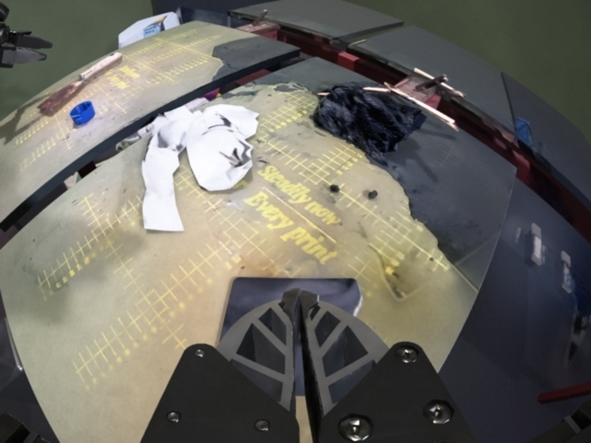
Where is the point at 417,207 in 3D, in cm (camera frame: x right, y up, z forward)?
(12.5, 1.4, 27.0)

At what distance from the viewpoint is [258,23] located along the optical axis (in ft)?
1.985

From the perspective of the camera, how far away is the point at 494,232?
25.8cm

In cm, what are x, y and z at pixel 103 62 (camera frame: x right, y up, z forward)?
(-40.1, 33.1, 42.6)

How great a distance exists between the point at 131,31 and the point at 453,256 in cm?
185.3

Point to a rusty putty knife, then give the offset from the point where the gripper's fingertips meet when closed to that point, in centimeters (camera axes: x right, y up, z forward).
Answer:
[98,66], offset (-40.5, 35.7, 29.9)

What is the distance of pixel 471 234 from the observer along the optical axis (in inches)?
10.02

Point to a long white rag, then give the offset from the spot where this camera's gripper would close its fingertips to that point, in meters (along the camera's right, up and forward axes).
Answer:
[163, 147], offset (-0.150, 0.121, 0.168)

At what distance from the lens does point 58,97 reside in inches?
14.58

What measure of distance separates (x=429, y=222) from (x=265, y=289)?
0.559 feet

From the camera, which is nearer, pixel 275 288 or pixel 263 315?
pixel 263 315

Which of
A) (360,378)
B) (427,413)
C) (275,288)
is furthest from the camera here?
(275,288)

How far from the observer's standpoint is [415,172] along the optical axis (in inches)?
11.77

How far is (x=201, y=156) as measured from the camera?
28.4cm

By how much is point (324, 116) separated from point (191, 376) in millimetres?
320

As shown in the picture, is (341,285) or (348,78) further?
(348,78)

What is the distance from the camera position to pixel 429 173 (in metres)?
0.300

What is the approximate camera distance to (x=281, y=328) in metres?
0.082
